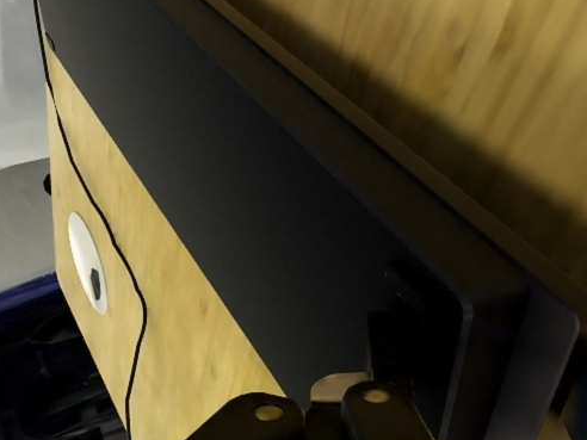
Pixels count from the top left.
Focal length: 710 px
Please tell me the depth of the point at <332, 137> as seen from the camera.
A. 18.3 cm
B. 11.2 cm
A
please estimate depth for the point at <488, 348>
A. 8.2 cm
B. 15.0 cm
B
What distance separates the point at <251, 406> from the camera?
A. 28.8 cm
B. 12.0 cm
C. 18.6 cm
B
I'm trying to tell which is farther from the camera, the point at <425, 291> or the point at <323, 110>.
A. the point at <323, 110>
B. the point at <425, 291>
A
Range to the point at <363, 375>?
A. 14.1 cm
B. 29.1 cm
A
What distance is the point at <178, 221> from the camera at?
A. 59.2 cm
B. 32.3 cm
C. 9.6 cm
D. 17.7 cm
B
